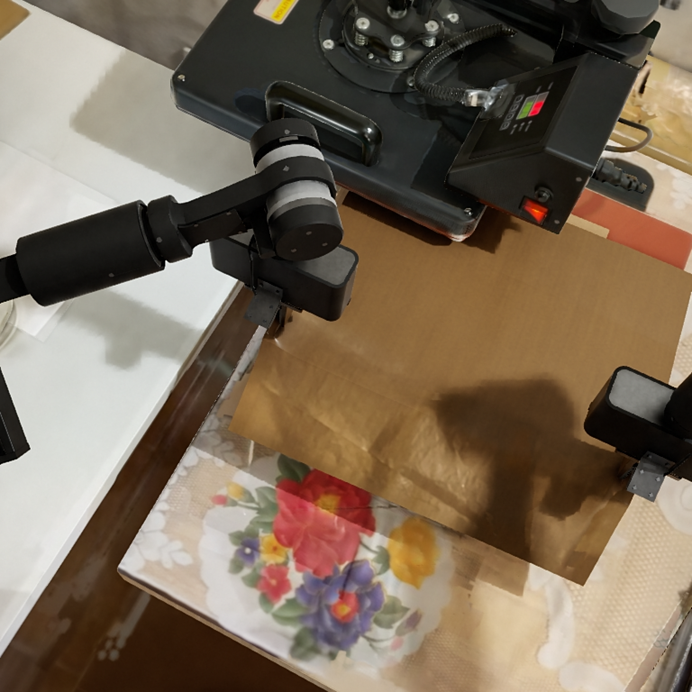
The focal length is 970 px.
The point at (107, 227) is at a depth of 75.8 cm.
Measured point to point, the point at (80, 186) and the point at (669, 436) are 82.0 cm apart.
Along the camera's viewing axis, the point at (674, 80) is 131.2 cm out.
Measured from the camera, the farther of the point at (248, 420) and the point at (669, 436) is the point at (248, 420).
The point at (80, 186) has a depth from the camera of 128.5 cm.
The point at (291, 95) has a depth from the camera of 104.3 cm.
